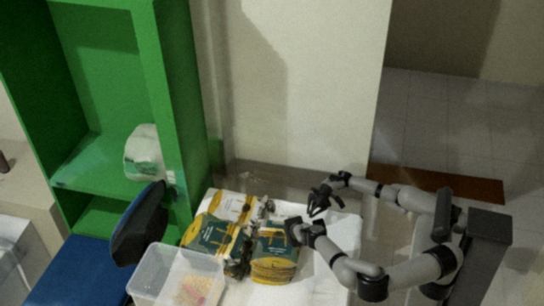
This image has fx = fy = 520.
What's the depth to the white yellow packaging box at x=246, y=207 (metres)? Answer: 2.17 meters
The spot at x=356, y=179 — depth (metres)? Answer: 2.17 meters
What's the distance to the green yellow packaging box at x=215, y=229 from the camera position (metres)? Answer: 1.99 meters
